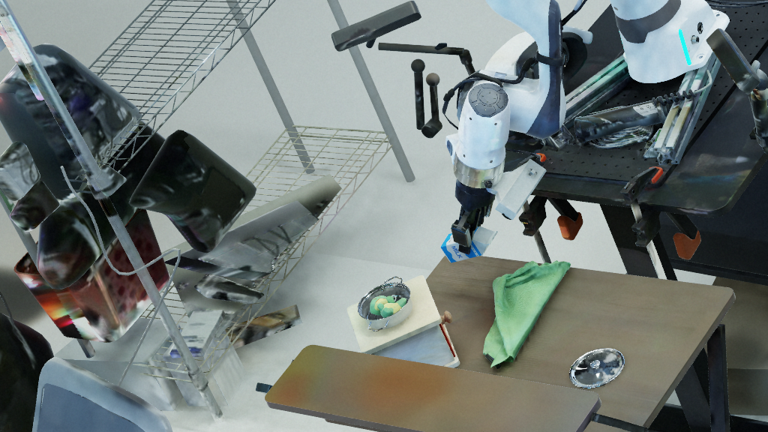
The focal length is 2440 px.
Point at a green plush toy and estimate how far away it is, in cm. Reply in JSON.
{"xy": [382, 301], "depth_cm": 428.1}
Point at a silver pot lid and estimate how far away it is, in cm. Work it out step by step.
Location: (606, 370)
Edges: (570, 381), (622, 355)
Size in pixels = √((622 - 570)² + (381 - 355)²) = 58 px
Physical size ≈ 9.8 cm
Depth = focal length × physical size / size in pixels = 2440 × 9.8 / 58 = 412.3 cm
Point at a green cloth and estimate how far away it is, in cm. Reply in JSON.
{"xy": [514, 309], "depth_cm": 434.8}
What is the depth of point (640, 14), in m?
4.513
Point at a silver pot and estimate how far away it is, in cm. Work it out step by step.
Location: (397, 287)
Edges: (364, 319), (410, 291)
Size in pixels = √((410 - 364)² + (319 - 291)²) = 54 px
Physical size ≈ 9.6 cm
Depth = focal length × physical size / size in pixels = 2440 × 9.6 / 54 = 433.8 cm
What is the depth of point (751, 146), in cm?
440.6
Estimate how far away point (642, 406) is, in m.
4.036
